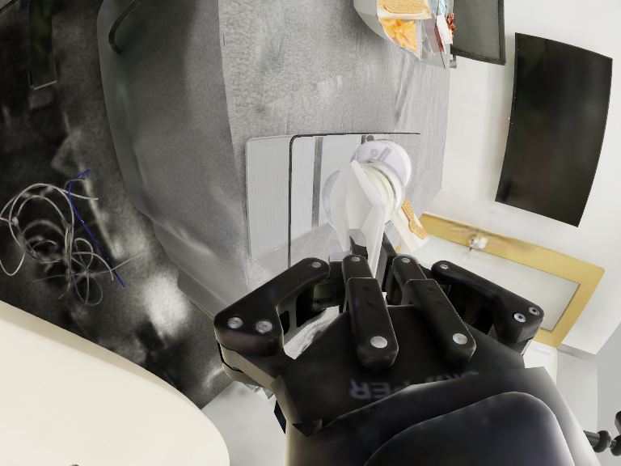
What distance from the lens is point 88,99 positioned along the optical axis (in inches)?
21.97

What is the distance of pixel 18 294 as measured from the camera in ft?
1.611

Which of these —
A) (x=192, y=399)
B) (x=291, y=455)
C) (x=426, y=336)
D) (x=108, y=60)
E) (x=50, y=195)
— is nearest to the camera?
(x=291, y=455)

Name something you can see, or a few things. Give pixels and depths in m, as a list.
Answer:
- white spool (404, 176): 0.326 m

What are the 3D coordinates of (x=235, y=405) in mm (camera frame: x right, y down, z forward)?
(-420, 970, 1323)

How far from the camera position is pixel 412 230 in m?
0.382

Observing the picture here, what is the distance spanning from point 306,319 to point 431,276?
6.2 cm

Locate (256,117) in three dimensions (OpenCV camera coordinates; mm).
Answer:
(-46, -99, 224)

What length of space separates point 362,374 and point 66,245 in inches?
35.88

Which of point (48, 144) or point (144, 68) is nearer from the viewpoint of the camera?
point (144, 68)

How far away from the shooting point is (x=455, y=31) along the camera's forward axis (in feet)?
3.695

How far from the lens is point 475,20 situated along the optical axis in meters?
1.028

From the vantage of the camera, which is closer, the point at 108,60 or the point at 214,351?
the point at 108,60

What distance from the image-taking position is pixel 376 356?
0.221ft

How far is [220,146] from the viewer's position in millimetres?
221

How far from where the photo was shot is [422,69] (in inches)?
21.08

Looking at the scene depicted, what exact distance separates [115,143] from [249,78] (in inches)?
10.31

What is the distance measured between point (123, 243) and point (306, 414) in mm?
962
